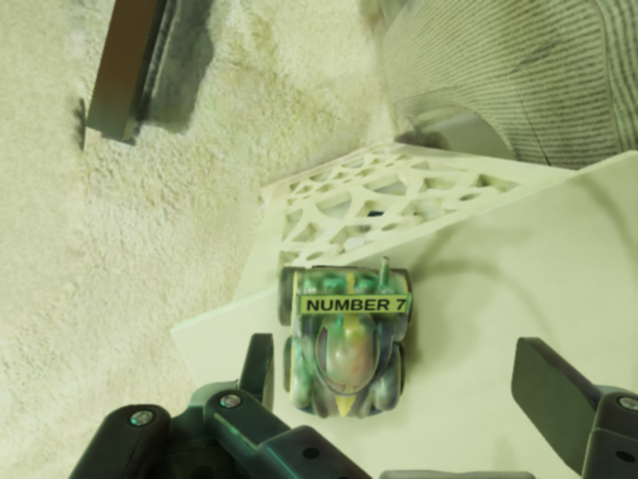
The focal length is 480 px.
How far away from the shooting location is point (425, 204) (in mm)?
387

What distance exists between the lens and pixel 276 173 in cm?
97.6

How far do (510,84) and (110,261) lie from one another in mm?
864

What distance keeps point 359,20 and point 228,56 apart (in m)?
0.258

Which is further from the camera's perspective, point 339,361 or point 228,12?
point 228,12

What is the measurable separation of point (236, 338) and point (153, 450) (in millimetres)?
163

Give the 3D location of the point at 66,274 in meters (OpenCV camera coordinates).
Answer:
(-0.529, 0.074, 1.009)

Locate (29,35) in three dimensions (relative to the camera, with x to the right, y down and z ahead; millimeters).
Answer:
(-543, -382, 903)

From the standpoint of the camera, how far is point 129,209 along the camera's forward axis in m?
0.982

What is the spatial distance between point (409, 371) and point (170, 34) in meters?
0.859

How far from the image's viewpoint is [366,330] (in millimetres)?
210

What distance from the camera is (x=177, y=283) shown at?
1.021 metres

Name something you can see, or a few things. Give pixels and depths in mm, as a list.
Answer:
- toy car (338, 377): 211 mm

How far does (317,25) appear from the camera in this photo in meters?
0.916

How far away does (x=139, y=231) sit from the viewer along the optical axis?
3.258 feet

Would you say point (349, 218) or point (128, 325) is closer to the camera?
point (349, 218)

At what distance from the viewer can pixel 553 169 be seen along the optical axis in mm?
328

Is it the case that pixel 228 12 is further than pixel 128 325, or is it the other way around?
pixel 128 325
